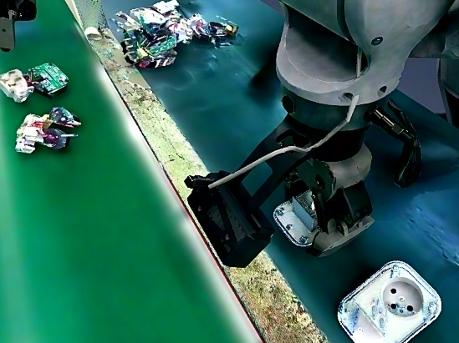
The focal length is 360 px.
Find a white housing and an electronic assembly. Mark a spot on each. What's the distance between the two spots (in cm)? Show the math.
White housing: at (378, 338), depth ≈ 30.5 cm
Electronic assembly: at (34, 129), depth ≈ 45.9 cm
Difference across the image ≈ 43.0 cm
Depth difference = 45.9 - 30.5 = 15.4 cm
Straight-line distance = √(difference across the image² + depth difference²) = √(43.0² + 15.4²) = 45.7 cm
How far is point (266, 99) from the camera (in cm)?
56.1
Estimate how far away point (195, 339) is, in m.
0.32
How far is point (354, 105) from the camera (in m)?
0.21
